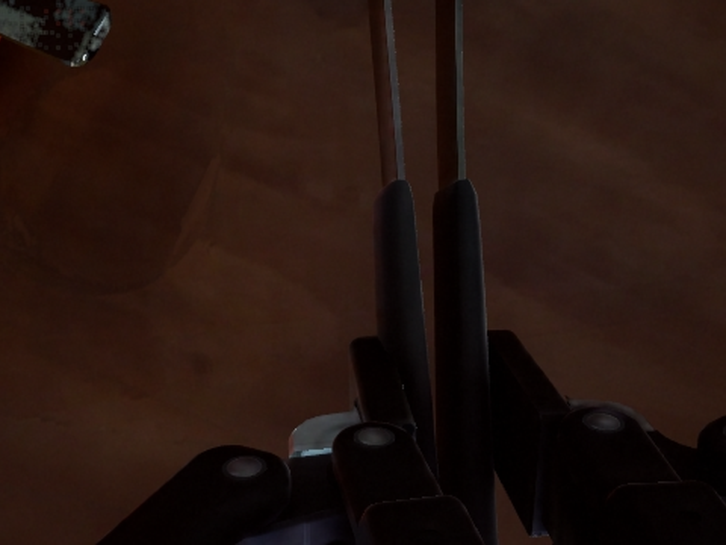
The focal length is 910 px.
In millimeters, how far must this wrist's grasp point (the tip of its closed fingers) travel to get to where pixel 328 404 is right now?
114

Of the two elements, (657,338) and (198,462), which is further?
(657,338)

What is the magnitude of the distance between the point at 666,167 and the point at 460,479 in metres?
0.177

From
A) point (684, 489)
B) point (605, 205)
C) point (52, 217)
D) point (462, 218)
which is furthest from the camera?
point (605, 205)

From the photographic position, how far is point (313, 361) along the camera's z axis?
0.284m

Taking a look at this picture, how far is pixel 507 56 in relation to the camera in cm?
28.8

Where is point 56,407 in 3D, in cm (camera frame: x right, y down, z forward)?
(-9.2, 4.1, 27.3)

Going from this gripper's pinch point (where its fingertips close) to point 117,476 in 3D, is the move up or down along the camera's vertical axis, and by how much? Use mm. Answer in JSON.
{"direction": "down", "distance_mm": 41}

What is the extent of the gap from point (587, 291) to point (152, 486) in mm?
151

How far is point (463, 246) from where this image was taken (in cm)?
15.8

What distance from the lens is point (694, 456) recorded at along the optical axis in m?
0.134

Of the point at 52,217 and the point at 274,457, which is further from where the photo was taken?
the point at 52,217

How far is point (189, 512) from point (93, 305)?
175 mm

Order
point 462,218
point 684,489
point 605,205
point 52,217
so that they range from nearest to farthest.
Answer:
point 684,489 → point 462,218 → point 52,217 → point 605,205

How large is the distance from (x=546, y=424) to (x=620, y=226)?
172mm

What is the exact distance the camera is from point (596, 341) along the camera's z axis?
29.7 cm

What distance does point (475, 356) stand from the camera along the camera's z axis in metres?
0.158

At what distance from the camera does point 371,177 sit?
0.284 metres

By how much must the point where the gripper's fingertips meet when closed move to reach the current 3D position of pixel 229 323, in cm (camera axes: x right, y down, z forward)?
(-5.3, -0.5, 10.4)

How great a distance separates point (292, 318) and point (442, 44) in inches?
5.11

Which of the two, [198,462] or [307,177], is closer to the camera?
[198,462]

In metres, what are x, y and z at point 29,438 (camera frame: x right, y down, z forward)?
(-0.100, 0.050, 0.272)

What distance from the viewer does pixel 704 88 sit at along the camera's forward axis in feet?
0.979

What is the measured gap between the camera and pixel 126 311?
0.901 feet

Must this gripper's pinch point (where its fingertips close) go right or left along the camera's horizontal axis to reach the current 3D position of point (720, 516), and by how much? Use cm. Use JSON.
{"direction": "right", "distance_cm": 2.7}

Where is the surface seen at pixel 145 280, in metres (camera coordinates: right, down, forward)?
(-0.066, 0.003, 0.275)

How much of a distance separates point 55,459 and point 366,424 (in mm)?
175
